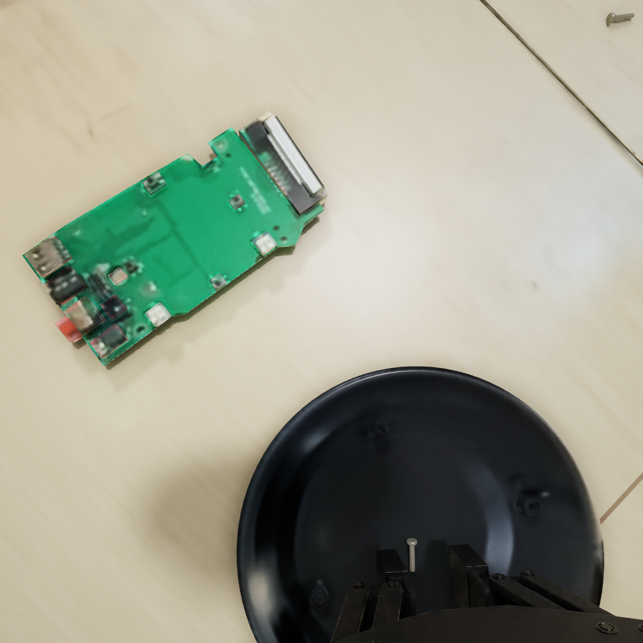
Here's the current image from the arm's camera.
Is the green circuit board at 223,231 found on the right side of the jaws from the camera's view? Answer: no
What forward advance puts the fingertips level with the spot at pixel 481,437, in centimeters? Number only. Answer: 2
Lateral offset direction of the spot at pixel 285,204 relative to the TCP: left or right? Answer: left
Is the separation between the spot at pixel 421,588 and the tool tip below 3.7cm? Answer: yes
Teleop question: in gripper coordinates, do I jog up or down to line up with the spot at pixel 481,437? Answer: up
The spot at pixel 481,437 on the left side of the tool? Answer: no
